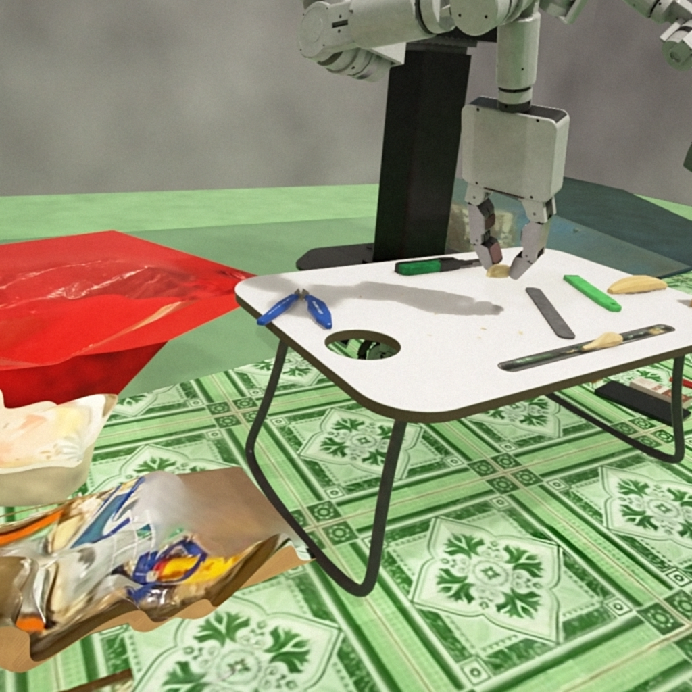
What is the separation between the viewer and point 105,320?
3.865ft

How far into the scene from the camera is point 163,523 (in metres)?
0.98

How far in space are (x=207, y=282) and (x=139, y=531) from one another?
1.727 feet

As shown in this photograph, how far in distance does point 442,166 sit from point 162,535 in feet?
3.42

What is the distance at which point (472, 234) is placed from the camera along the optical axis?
1.09 metres

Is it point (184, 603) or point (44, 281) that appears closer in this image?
point (184, 603)

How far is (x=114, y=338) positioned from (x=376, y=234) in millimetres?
740

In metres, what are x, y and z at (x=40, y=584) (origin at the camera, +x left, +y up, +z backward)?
(0.428, -0.334, -0.889)

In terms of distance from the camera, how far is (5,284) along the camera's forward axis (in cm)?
125.9

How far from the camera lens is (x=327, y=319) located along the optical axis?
1002 mm

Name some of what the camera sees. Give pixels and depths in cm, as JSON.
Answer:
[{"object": "black phone", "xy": [613, 390], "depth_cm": 167.1}, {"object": "long green flat bar", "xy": [583, 284], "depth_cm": 127.4}, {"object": "brown cardboard box", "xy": [112, 555], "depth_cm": 92.5}, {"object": "blue handled cutters", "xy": [319, 308], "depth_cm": 104.4}]

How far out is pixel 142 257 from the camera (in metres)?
1.41

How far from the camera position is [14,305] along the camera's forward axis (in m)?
1.16

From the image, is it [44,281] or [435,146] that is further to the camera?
[435,146]

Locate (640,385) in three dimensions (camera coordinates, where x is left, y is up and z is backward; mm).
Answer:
(-781, -105, -1687)

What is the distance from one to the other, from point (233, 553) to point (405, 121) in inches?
40.36

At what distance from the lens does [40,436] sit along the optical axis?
1113mm
